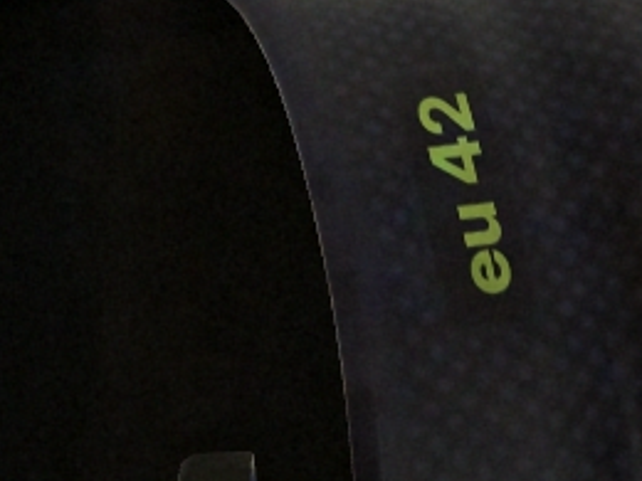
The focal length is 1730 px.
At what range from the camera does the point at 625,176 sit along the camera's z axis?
16.1 centimetres

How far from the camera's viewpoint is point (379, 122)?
0.528 ft

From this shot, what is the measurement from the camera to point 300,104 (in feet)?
0.529

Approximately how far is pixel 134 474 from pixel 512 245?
0.254 ft

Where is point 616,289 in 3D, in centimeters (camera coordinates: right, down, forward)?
(2.7, 0.4, 15.8)

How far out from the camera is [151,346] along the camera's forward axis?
0.214 m

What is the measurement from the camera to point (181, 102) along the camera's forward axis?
0.210m

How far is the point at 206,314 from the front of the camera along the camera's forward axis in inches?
8.37

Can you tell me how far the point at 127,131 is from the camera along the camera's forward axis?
21.1 centimetres

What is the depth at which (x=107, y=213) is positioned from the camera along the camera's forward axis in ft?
0.700

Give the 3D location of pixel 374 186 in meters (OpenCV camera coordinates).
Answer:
(0.005, -0.005, 0.157)

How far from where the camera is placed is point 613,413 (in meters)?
0.155

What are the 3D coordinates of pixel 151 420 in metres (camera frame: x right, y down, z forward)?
(-0.021, 0.022, 0.215)

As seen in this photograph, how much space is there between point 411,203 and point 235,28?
2.25 inches

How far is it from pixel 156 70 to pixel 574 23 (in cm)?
6.0
